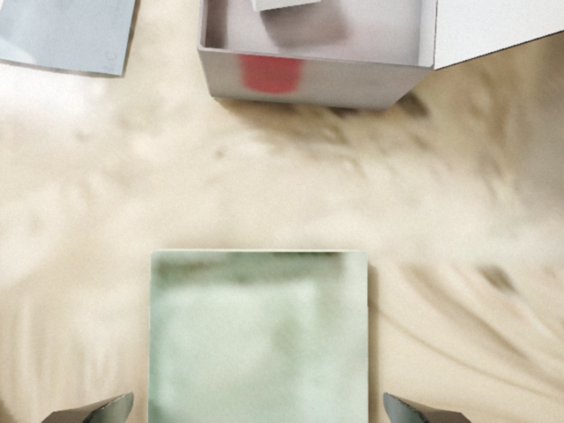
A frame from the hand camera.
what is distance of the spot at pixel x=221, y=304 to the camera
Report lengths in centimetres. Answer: 15.5
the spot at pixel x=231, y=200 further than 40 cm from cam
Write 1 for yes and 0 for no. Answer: 0
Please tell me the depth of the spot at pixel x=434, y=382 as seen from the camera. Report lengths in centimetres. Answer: 17.8
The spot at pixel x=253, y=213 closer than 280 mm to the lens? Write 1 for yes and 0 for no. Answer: 1
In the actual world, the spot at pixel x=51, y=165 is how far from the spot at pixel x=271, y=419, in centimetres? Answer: 13.0
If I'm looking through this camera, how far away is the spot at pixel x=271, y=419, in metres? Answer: 0.155
